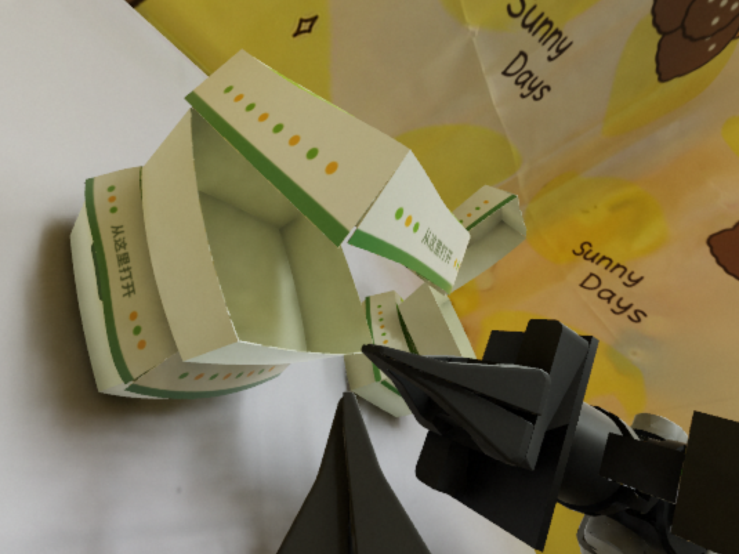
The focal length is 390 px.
In this image, is point (33,65) over 40 cm away from the camera? (Y/N)
N
Point (126,141) and point (69,361): which one is nearer to the camera? Reply in plain English.
In the comparison between point (126,141) and point (69,361), the closer to the camera is point (69,361).
If I drew a straight line from point (33,65) to point (607,518), how long would it be (cm)? Roughly is fine. Reply in plain English.
The estimated distance from point (607,518) to point (33,65) is 47 cm.
